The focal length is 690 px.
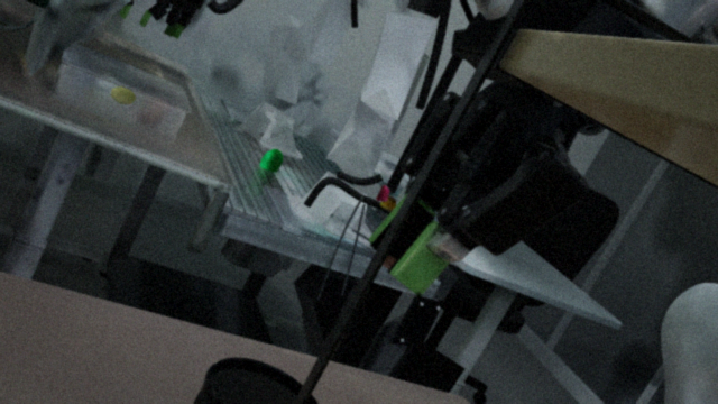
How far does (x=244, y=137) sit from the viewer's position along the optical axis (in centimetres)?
207.9

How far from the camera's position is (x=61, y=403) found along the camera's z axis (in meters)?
0.484

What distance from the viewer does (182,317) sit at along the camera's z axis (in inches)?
88.84

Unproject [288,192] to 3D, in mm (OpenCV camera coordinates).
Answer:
(-179, -24, 1772)

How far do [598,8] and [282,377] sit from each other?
30.0 centimetres

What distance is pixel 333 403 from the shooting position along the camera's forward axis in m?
0.667

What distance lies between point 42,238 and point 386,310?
82.9 centimetres

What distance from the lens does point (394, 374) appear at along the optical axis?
1.679 metres

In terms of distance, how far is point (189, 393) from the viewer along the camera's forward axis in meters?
0.568

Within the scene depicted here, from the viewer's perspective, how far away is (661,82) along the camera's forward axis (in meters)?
0.116

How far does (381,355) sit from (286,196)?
447 millimetres

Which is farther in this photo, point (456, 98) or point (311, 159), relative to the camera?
point (311, 159)

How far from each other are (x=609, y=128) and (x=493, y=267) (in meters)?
1.643

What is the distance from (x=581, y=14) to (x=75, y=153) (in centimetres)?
138.1

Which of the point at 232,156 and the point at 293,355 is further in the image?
the point at 232,156

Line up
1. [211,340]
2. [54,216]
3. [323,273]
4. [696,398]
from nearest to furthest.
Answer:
[211,340] → [696,398] → [54,216] → [323,273]

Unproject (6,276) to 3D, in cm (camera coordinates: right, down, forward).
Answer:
(-30.3, 6.4, 59.4)

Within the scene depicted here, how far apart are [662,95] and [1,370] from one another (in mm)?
496

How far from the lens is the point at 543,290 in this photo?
1.876 m

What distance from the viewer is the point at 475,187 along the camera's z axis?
35.5cm

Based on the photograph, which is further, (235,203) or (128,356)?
(235,203)

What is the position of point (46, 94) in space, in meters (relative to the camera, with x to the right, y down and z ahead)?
(-0.645, -0.221, 1.429)

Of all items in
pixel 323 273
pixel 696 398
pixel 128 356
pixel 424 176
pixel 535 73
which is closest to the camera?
pixel 535 73
